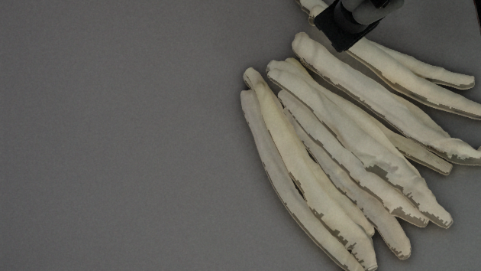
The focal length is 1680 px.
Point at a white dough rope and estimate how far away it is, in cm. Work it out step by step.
Position in the image: (407, 213)
Opposite edges: (277, 97), (418, 226)
Size in pixels = √((418 − 277)² + (226 − 97)²) = 191 px
Real size ≈ 29.2 cm
Distance = focal length × real size / size in pixels = 1680 × 29.2 / 191 = 256.8 cm
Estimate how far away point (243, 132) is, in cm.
256.6
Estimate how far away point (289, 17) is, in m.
2.651
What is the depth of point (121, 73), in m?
2.611
